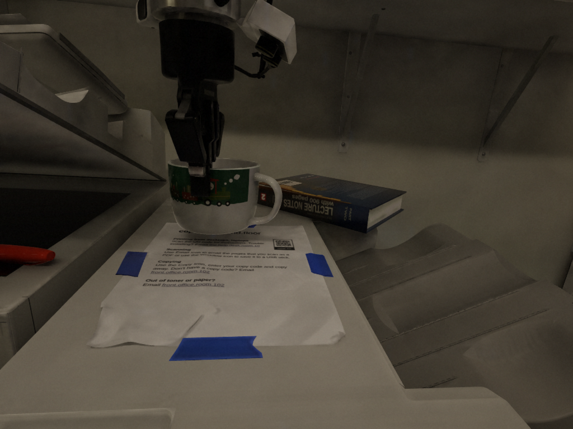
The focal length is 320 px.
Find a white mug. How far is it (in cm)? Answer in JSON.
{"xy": [243, 176], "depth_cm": 38.9}
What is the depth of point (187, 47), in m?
0.30
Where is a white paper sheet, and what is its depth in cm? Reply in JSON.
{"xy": [215, 285], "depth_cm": 33.1}
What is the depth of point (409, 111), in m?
0.85
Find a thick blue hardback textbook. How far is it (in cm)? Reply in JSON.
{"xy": [339, 197], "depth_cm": 56.1}
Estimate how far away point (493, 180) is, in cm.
93.5
